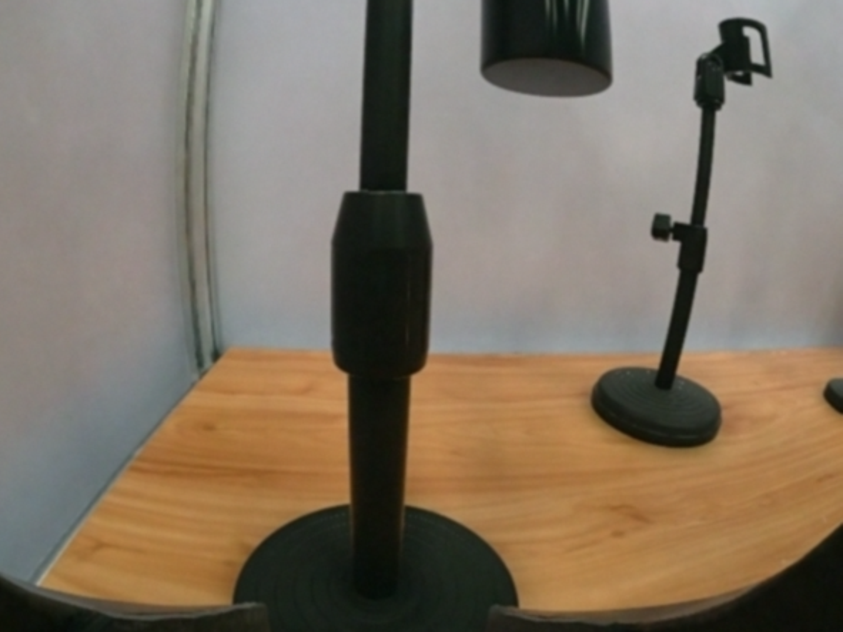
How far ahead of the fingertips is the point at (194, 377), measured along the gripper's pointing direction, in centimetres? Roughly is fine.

about 35 cm

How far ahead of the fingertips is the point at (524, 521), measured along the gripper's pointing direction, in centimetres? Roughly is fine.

about 11 cm

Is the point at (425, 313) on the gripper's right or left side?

right

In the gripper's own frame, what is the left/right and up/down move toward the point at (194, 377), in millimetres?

left 209 mm, then down 39 mm

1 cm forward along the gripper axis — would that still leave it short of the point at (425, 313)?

yes

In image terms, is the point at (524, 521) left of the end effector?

no

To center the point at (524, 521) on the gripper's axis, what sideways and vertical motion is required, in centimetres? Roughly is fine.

right 7 cm, then down 5 cm

